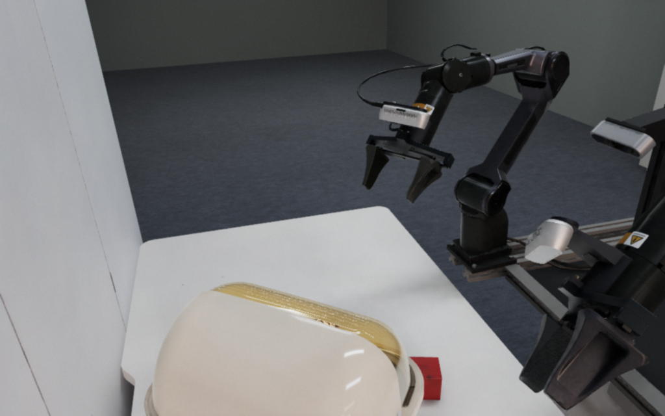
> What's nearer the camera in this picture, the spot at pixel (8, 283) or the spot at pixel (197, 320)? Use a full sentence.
Checking the spot at pixel (8, 283) against the spot at pixel (197, 320), the one with less depth is the spot at pixel (8, 283).
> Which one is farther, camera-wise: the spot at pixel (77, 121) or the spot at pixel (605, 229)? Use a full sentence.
Of the pair the spot at pixel (77, 121) and the spot at pixel (605, 229), the one farther out is the spot at pixel (605, 229).
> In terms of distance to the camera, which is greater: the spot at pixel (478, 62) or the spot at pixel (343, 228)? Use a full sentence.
Of the pair the spot at pixel (478, 62) and the spot at pixel (343, 228), the one farther out is the spot at pixel (343, 228).
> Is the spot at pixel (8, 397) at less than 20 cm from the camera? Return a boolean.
false
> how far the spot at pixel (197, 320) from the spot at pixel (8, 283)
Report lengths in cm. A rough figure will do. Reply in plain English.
Straight-line distance, the spot at pixel (197, 320) to the spot at pixel (8, 283): 21 cm.
